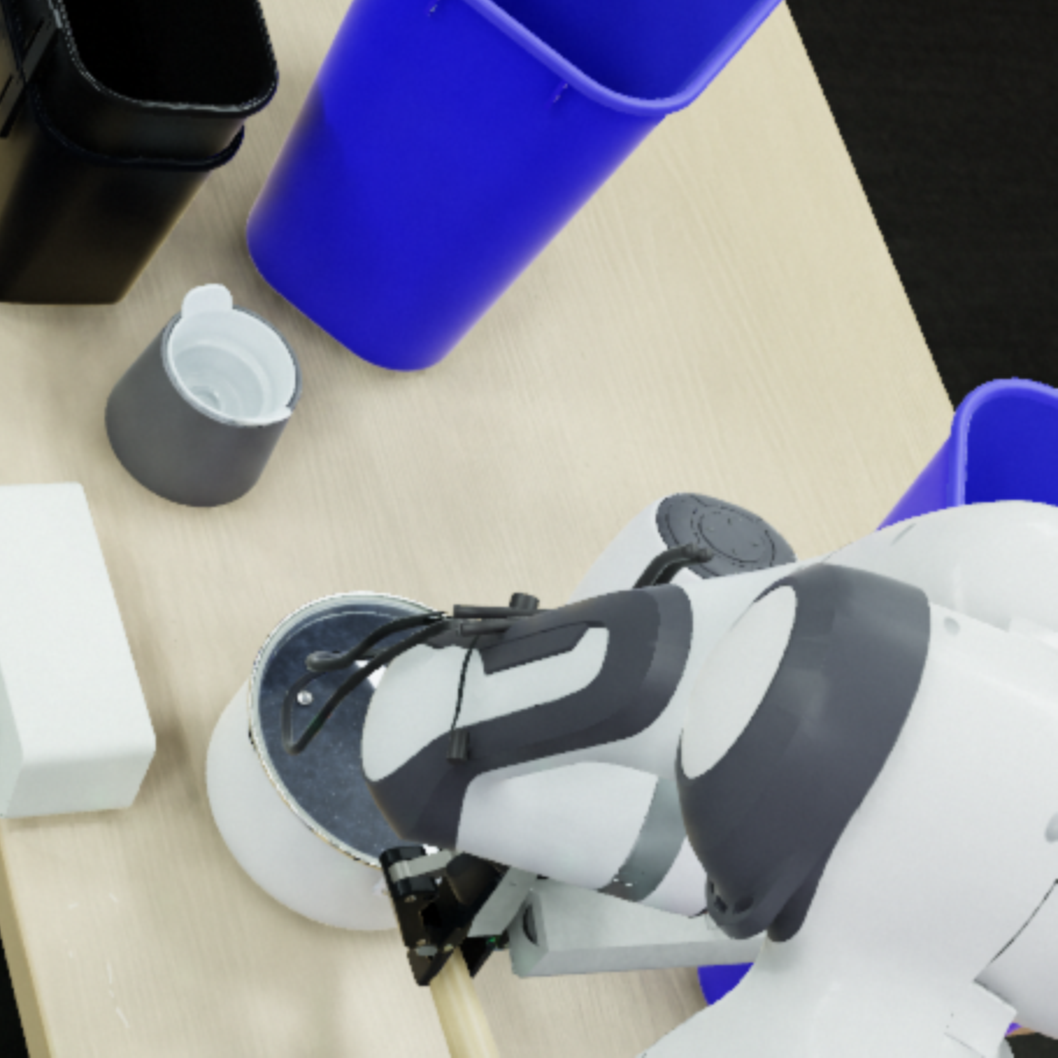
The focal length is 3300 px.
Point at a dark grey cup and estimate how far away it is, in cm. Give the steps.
Location: (210, 447)
Opposite edges: (128, 367), (253, 487)
Apparent size = √((253 − 128)² + (487 − 367)²) = 173 px
Actual size ≈ 10.0 cm
Distance = focal length × actual size ÷ apparent size = 3300 × 10.0 ÷ 173 = 190.8 cm
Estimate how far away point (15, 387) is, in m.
1.883
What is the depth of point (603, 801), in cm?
138.7
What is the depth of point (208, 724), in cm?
180.7
